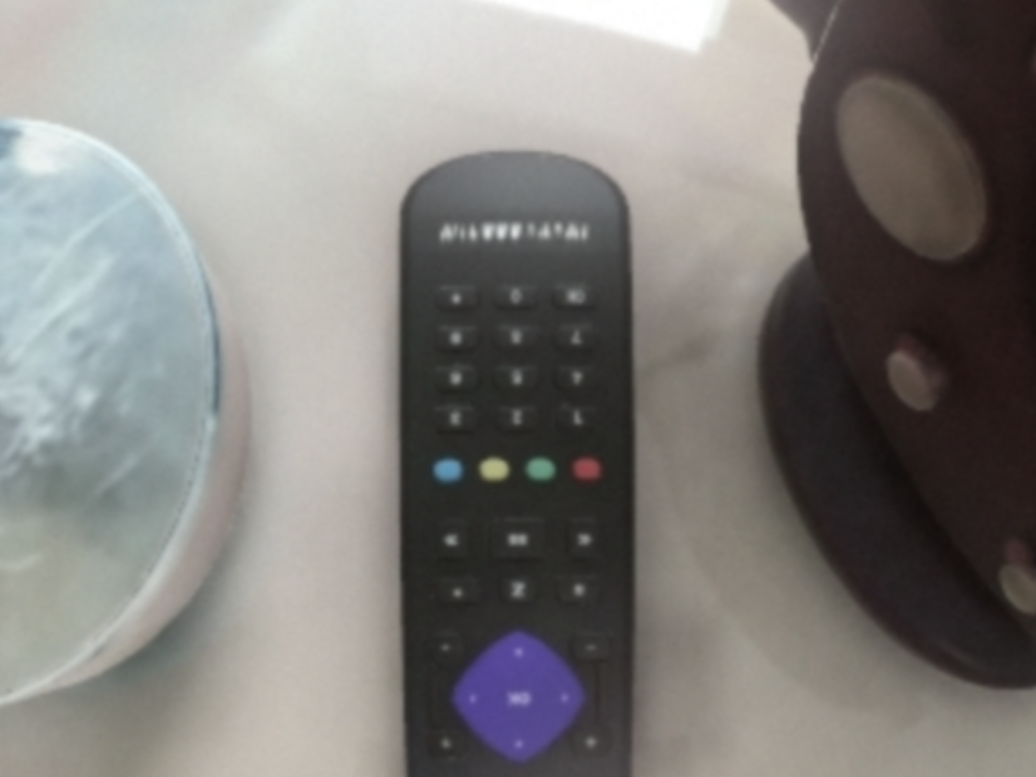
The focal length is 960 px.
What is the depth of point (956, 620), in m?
0.210
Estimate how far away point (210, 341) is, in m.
0.192
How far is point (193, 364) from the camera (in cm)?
19.2
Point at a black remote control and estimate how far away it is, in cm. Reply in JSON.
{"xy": [549, 358], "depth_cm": 20.6}
